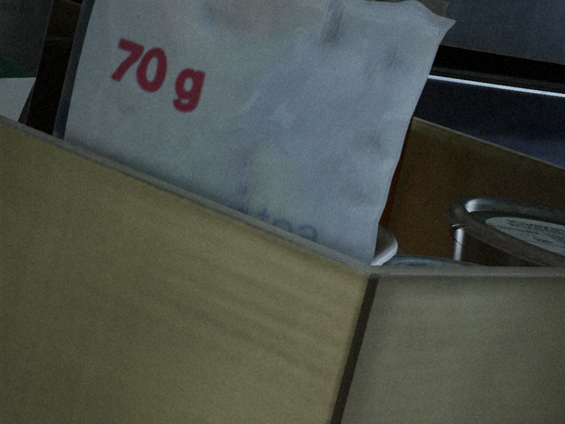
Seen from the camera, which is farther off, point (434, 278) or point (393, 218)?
point (393, 218)
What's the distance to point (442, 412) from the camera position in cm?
about 50.6 cm
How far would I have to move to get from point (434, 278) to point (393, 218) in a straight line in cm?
about 36.5 cm
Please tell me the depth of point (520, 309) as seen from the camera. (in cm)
about 52.0 cm
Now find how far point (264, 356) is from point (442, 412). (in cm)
about 5.6 cm
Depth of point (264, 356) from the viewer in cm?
about 48.2 cm
